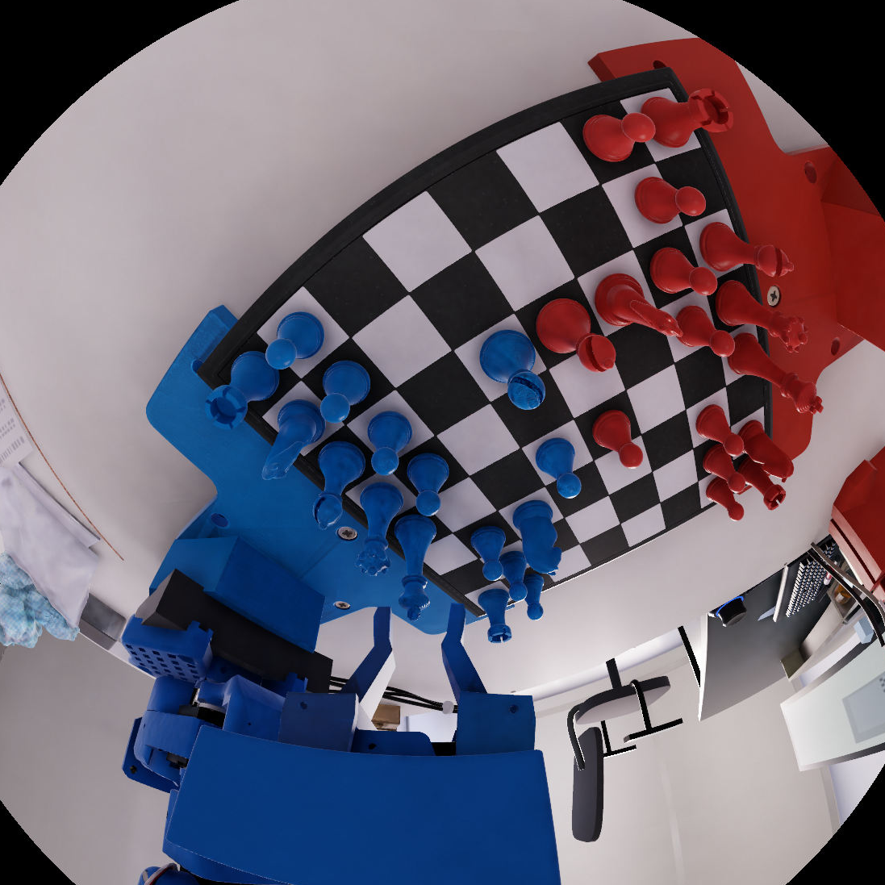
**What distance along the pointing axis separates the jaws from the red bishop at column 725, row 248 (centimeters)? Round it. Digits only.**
3

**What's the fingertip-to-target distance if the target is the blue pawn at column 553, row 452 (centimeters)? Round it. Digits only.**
7

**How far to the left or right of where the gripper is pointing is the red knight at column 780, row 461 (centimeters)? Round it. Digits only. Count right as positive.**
14

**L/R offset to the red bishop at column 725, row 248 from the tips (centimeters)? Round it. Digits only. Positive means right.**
9

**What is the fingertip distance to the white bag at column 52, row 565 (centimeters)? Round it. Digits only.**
28

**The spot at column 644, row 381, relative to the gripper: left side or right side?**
right

